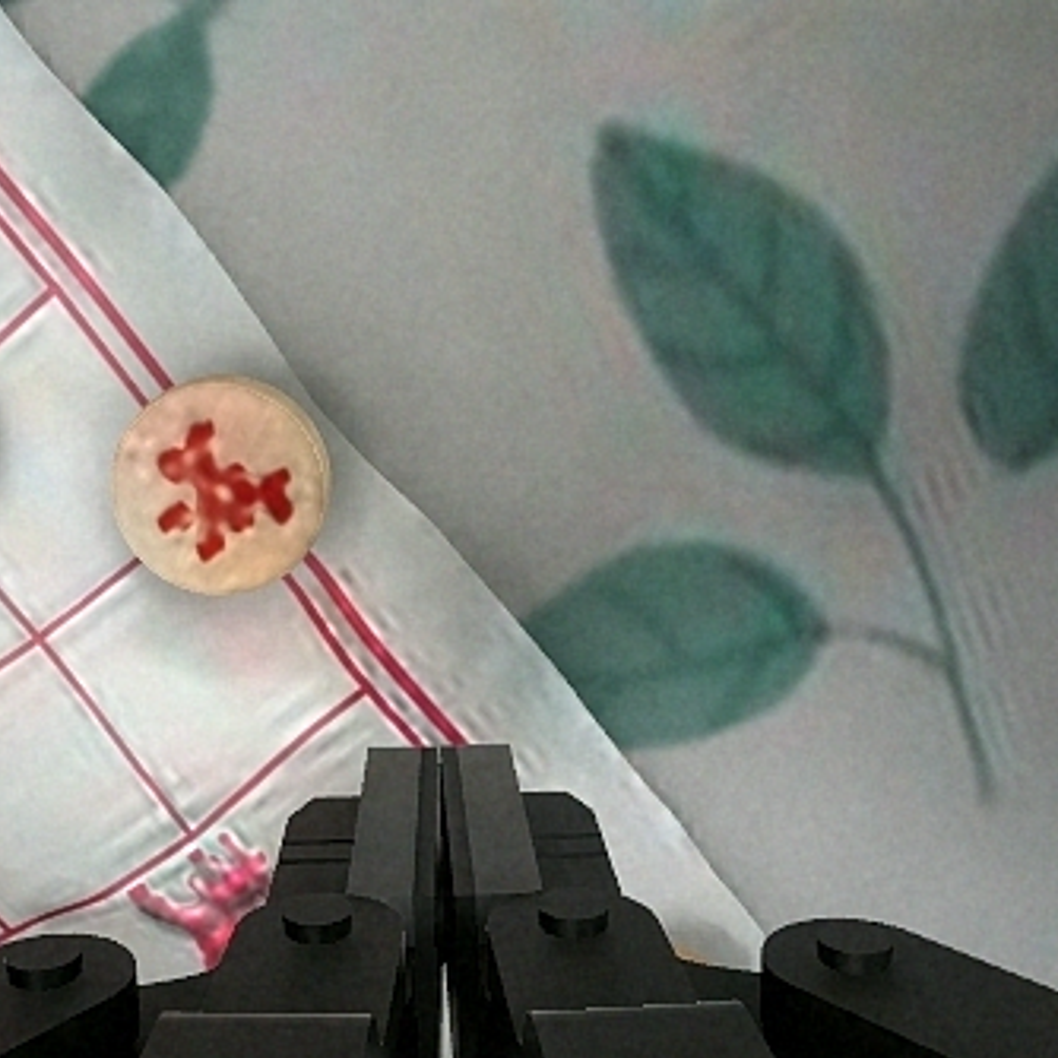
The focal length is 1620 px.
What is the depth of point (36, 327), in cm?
18.8
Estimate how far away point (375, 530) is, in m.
0.193
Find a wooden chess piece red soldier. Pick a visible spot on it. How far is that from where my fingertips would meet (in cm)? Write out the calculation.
Where the fingertips would meet: pixel (442, 869), depth ≈ 15.2 cm
Wooden chess piece red soldier: pixel (223, 508), depth ≈ 18.2 cm
Ahead = object depth - fingertip depth = 18.2 - 15.2 = 3.0 cm
Right of the fingertips ≈ -2.4 cm
Down from the fingertips ≈ -3.5 cm
Straight-line distance = sqrt(ahead^2 + right^2 + down^2) = sqrt(3.0^2 + (-2.4)^2 + (-3.5)^2) = 5.2 cm
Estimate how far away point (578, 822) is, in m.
0.144
